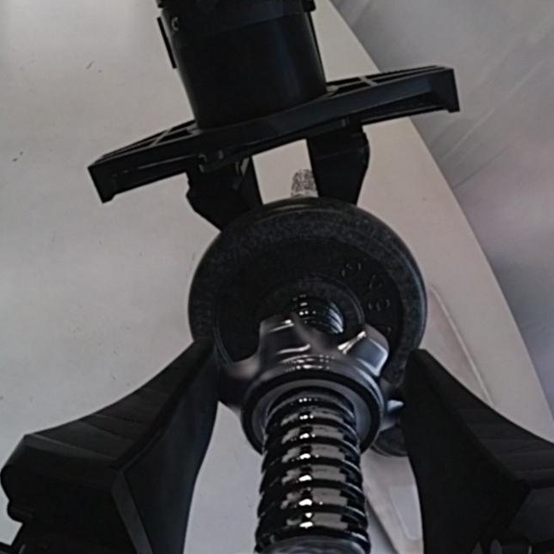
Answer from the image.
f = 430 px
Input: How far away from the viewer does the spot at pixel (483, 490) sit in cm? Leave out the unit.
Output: 6.2
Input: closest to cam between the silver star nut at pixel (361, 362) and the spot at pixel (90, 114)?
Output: silver star nut at pixel (361, 362)
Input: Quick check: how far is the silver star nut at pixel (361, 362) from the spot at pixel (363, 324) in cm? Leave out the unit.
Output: 1.1
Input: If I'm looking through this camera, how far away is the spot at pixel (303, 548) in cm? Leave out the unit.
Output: 7.0
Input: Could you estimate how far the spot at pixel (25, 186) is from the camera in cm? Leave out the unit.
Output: 35.1
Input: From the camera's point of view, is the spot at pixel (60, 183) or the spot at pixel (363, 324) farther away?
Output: spot at pixel (60, 183)
